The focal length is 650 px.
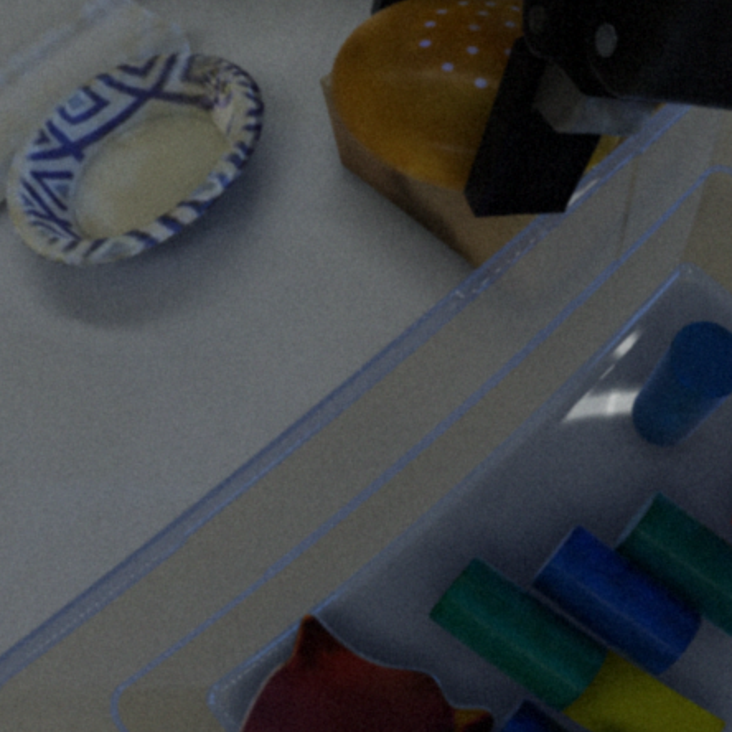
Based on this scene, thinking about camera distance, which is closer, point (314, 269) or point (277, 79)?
point (314, 269)

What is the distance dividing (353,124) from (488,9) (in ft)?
0.146

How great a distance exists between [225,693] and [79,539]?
9.6 centimetres

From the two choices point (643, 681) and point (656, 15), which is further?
point (643, 681)

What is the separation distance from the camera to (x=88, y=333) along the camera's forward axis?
1.036 ft

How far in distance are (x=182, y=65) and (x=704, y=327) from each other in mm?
309

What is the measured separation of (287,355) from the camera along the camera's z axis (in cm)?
29.6

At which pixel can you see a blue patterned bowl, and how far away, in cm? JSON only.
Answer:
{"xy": [188, 131], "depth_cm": 36.1}

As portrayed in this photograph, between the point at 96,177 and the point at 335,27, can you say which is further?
the point at 335,27

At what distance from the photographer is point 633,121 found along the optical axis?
0.305ft

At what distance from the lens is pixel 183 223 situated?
0.289 metres

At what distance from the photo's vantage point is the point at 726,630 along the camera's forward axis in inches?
7.99

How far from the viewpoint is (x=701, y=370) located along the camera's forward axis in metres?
0.201

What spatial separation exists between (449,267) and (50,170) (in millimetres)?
236

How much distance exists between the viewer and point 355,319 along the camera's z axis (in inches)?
11.75

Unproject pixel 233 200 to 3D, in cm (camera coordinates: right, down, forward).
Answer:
(-7.2, -8.8, 33.7)

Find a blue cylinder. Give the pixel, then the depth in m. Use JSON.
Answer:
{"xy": [660, 614], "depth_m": 0.200}

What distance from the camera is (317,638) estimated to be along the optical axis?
0.751ft

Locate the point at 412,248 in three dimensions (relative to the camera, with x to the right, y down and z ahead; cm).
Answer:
(2.3, -5.7, 31.0)
